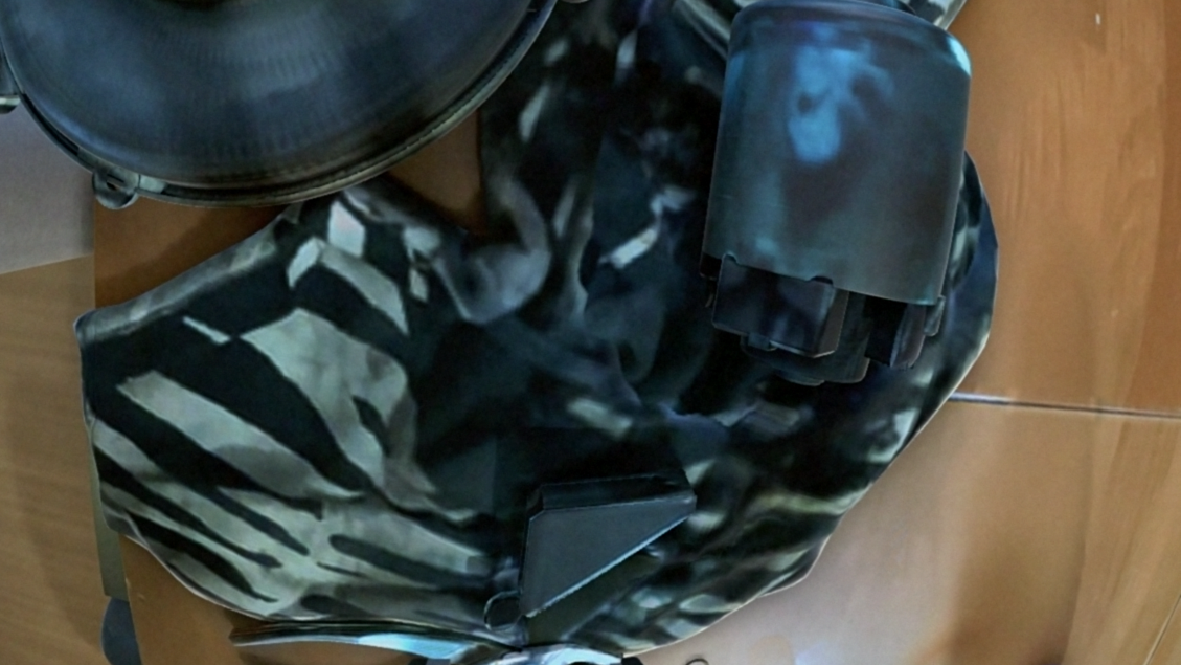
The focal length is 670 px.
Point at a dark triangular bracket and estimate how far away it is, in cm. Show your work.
Pixel: (560, 553)
Edge pixels: (544, 481), (601, 573)
Size in the image = sqrt((601 - 544)**2 + (573 - 481)**2) = 108 px
Actual size ~ 3.5 cm
Depth = focal length * actual size / size in the image = 670 * 3.5 / 108 = 21.7 cm
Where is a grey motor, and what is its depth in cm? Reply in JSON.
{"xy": [792, 173], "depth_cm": 13.5}
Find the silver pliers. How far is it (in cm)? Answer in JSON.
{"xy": [482, 659], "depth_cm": 24.0}
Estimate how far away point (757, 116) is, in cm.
14.0
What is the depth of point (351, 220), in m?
0.196
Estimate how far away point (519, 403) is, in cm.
20.8
